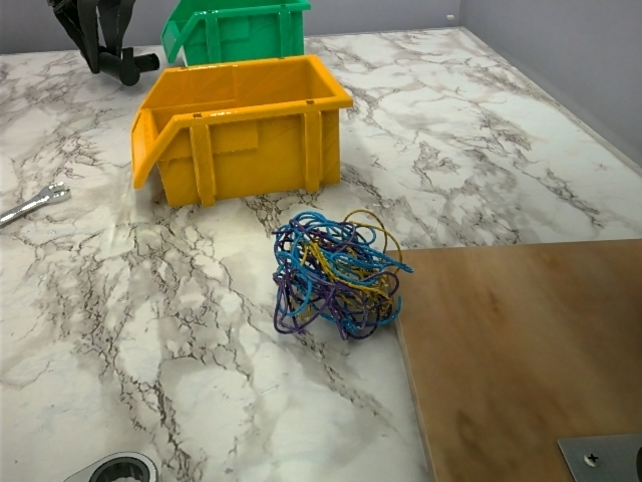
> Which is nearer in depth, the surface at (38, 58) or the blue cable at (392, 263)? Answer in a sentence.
Of the surface at (38, 58) and the blue cable at (392, 263), the lower depth value goes to the blue cable at (392, 263).
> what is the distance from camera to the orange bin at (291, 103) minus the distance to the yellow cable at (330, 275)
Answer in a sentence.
Measured from the camera, the orange bin at (291, 103) sits behind the yellow cable at (330, 275) by 13.1 cm.
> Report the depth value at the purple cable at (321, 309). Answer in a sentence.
The distance between the lens and the purple cable at (321, 309) is 37.3 cm.
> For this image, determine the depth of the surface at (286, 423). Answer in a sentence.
The surface at (286, 423) has a depth from the camera of 34.4 cm.
